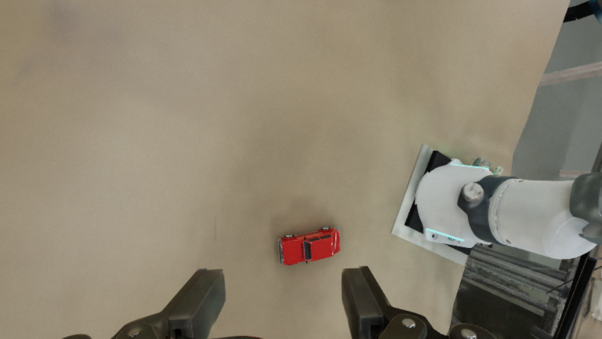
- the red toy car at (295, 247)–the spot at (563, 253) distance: 37.3 cm
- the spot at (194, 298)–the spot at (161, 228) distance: 30.8 cm
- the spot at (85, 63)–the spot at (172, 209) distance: 21.9 cm
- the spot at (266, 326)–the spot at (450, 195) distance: 40.4 cm
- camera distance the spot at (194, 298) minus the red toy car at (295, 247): -31.5 cm
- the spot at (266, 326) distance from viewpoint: 45.8 cm
